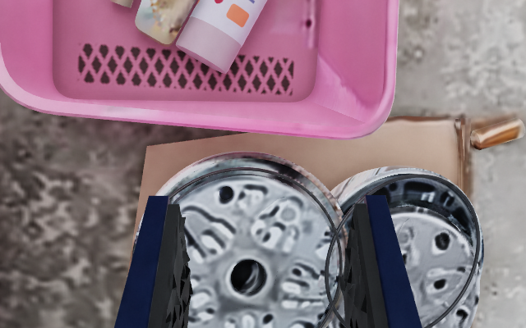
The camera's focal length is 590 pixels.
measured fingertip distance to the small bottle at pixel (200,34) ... 27.7 cm
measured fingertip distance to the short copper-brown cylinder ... 36.8 cm
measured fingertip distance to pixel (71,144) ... 31.5 cm
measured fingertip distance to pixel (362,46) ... 23.9 cm
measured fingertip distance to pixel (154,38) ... 29.5 cm
